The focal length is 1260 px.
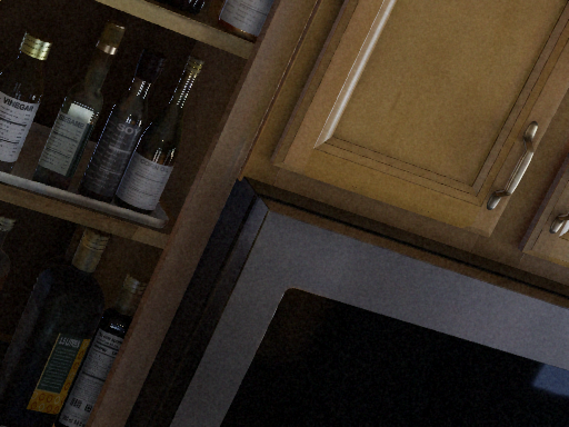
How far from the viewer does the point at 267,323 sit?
58.59 inches

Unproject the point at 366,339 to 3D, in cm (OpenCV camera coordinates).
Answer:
(10.0, 15.4, 154.2)

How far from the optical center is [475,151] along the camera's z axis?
5.211ft

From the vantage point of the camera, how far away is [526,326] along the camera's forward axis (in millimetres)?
1612

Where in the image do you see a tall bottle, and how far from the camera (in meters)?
(61,146), 1.474 meters

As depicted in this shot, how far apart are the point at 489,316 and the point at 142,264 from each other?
456 millimetres

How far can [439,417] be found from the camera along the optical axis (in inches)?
64.01

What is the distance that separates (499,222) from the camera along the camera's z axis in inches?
65.19

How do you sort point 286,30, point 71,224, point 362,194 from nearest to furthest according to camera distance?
point 286,30 → point 362,194 → point 71,224

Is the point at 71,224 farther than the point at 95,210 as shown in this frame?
Yes

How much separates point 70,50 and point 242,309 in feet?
1.504

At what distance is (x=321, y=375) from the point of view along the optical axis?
1.542 m

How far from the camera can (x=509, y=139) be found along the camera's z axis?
158.6 cm

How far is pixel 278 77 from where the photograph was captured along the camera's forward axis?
4.854ft

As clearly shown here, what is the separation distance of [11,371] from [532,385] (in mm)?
670

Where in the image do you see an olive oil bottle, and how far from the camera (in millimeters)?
[70, 330], 1555 millimeters

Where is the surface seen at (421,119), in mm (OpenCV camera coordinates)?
(168, -115, 1545)

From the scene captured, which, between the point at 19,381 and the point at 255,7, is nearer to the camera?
the point at 255,7

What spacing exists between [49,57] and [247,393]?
0.526 meters

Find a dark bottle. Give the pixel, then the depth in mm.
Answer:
(117, 154), 1497 mm
